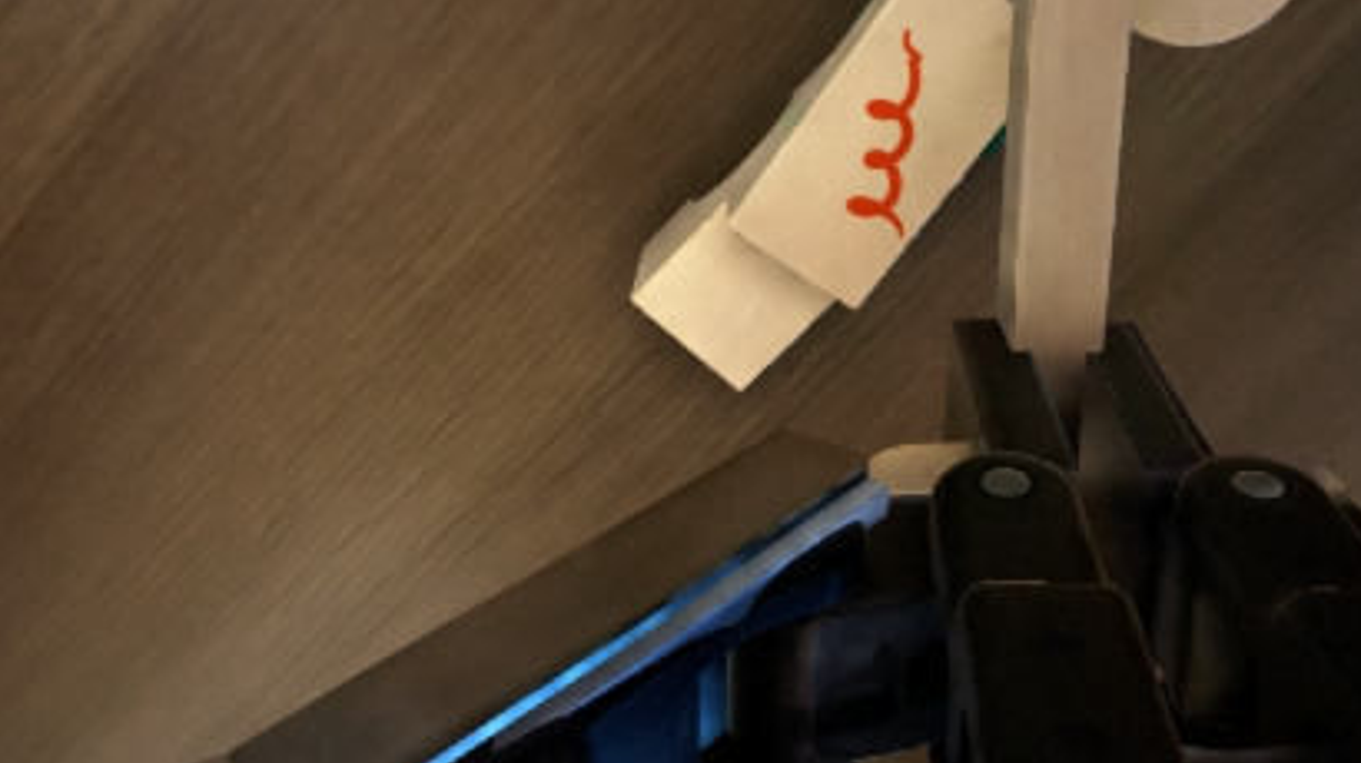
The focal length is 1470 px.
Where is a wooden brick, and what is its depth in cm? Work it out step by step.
Pixel: (1047, 121)
Edge pixels: (1006, 122), (1121, 130)
Size in the image = √((1121 - 1006)² + (130 - 122)²) = 115 px
Actual size ≈ 1.2 cm
Depth = focal length × actual size / size in the image = 1470 × 1.2 / 115 = 15.3 cm
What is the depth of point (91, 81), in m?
0.297
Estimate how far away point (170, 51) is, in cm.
29.4
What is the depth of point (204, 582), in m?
0.344
